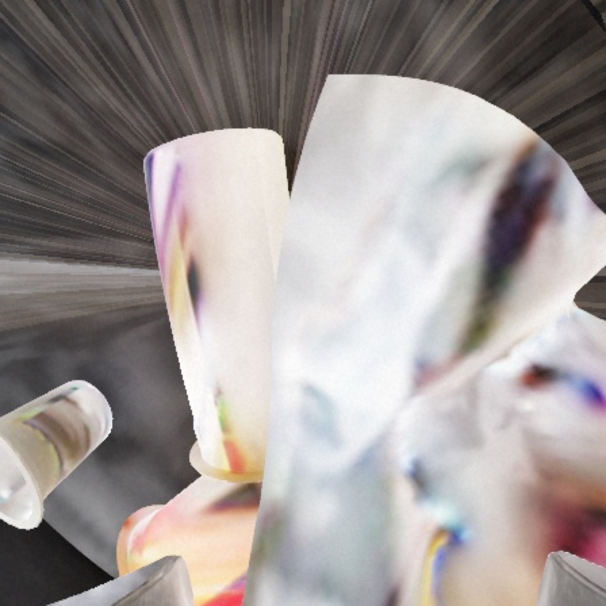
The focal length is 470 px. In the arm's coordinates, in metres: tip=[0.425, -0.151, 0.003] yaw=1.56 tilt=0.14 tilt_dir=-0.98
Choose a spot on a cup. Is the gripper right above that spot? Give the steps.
Cup: at (12, 447)
Where the gripper would land: (379, 475)
Offset right in the picture ≈ -0.101 m
Offset up in the picture ≈ 0.003 m
Picture right, in the arm's axes = (cos(yaw), sin(yaw)) = (cos(1.56), sin(1.56)) = (0.011, 1.000)
Picture up, in the arm's axes = (-sin(yaw), cos(yaw)) = (-1.000, 0.011)
Move = offset right * picture right + offset up * picture up = -0.101 * (0.011, 1.000) + 0.003 * (-1.000, 0.011) = (-0.004, -0.101) m
Target = tip + move = (0.425, -0.151) + (-0.004, -0.101) = (0.421, -0.252) m
Length of the move = sqrt((-0.004)^2 + (-0.101)^2) = 0.101 m
Lined up (within 0.02 m)? 0.101 >= 0.02, so no
